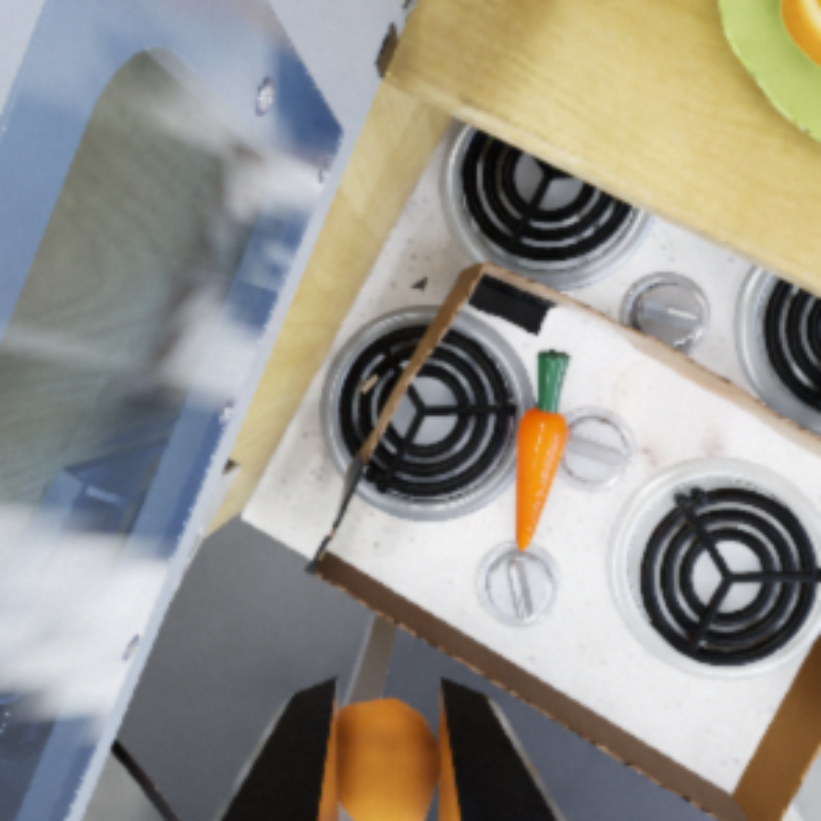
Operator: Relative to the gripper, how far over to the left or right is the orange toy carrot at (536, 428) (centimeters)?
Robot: right 8.8
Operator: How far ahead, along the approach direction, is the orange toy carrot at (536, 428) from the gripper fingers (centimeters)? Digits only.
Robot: 29.4
